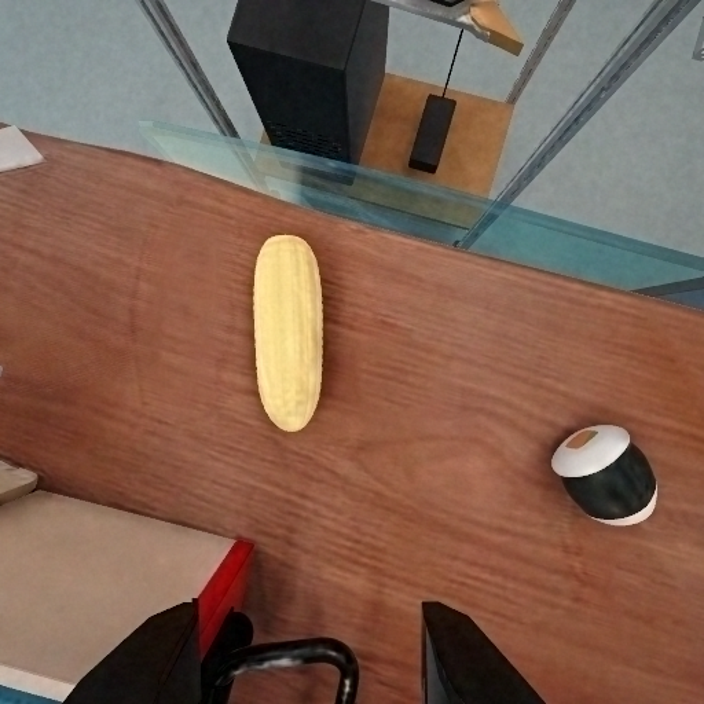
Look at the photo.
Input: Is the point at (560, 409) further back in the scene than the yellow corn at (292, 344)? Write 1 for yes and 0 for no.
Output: 1
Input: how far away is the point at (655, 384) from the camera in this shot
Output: Approximately 179 mm
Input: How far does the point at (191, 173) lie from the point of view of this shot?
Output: Approximately 191 mm
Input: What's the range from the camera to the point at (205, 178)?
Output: Approximately 191 mm
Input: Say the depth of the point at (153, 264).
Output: Approximately 190 mm
